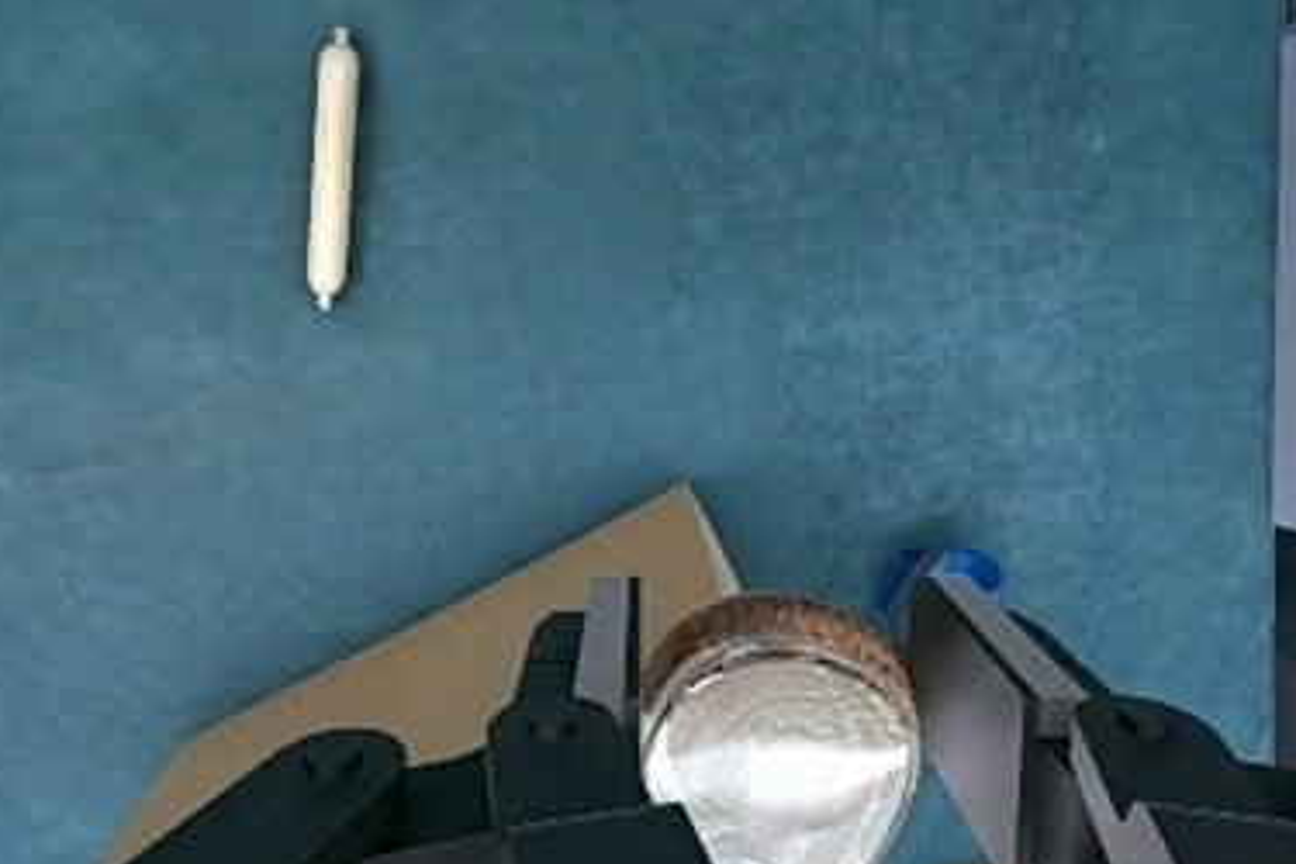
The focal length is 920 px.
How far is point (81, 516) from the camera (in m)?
0.347
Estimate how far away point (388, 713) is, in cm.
30.6
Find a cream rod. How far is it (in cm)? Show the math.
Pixel: (340, 119)
Edge pixels: (324, 310), (341, 28)
Span in the image = √((341 - 324)² + (310 - 28)²) = 283 px
True span ≈ 9.8 cm
Depth = focal length × true span / span in the image = 920 × 9.8 / 283 = 31.9 cm
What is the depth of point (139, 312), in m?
0.334
